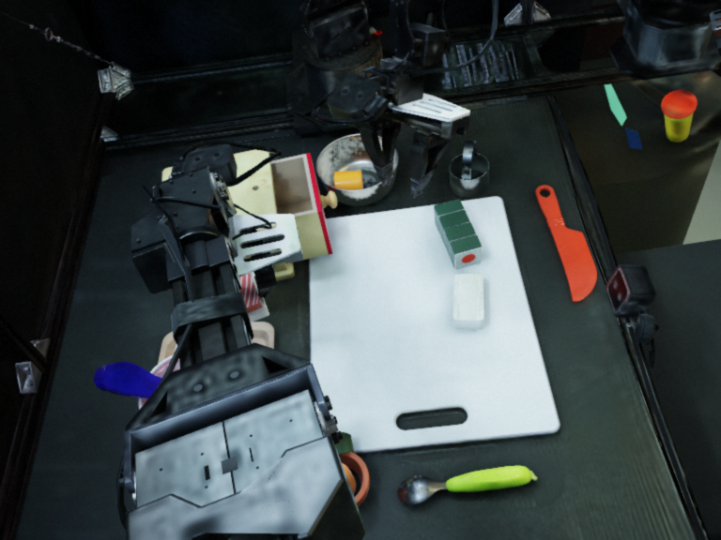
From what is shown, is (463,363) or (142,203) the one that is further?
(142,203)

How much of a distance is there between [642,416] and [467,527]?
0.232 m

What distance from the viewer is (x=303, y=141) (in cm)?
113.3

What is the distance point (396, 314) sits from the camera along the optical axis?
0.891 m

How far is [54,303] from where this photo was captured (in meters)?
0.968

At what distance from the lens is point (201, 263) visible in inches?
18.28

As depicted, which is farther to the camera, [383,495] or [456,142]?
[456,142]

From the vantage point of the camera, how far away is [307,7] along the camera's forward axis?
1.012 m

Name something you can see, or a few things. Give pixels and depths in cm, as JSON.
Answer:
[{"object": "round metal cutter", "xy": [459, 187], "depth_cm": 100.2}, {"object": "red knife", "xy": [587, 277], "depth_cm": 89.3}, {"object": "green block", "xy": [458, 254], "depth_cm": 89.3}, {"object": "blue utensil", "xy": [135, 378], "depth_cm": 72.1}, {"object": "green handled spoon", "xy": [407, 492], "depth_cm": 74.5}]

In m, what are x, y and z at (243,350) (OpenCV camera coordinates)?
(-0.064, 0.044, 0.384)

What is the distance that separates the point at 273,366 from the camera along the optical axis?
0.374 m

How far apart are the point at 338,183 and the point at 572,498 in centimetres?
52.4

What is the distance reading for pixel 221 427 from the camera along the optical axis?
338mm

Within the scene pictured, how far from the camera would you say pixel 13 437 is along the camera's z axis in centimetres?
83.9

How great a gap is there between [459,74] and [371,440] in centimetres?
67.9

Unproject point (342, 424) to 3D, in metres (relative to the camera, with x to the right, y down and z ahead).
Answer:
(-0.021, 0.178, 0.806)

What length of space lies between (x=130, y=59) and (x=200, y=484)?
3.649 ft

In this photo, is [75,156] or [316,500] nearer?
[316,500]
